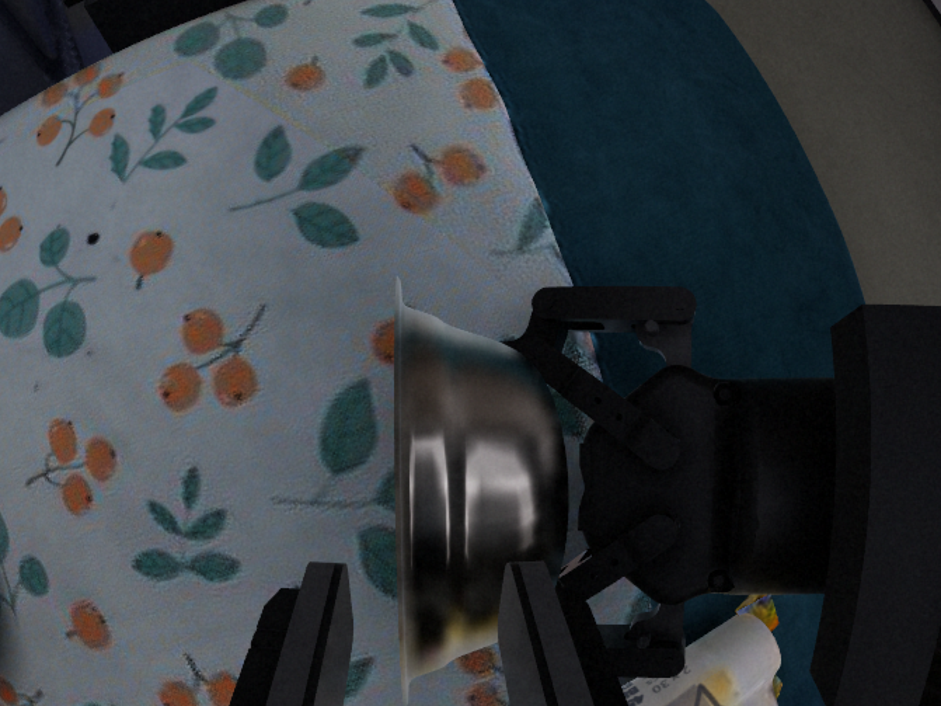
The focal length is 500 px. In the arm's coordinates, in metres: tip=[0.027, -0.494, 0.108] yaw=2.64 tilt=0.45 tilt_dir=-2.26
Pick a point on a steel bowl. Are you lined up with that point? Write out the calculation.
Steel bowl: pixel (469, 428)
Where the gripper would land: (419, 596)
Offset right in the picture ≈ 0.012 m
Offset up in the picture ≈ 0.036 m
Picture right, in the arm's axes = (cos(yaw), sin(yaw)) = (cos(2.64), sin(2.64)) = (-0.877, 0.481)
Picture up, in the arm's axes = (-sin(yaw), cos(yaw)) = (-0.481, -0.877)
Move = offset right × picture right + offset up × picture up = 0.012 × (-0.877, 0.481) + 0.036 × (-0.481, -0.877) = (-0.028, -0.026) m
Target = tip + move = (0.027, -0.494) + (-0.028, -0.026) = (-0.001, -0.520) m
Distance to move = √((-0.028)² + (-0.026)²) = 0.038 m
Lined up (within 0.02 m)? 0.038 ≥ 0.02, so no
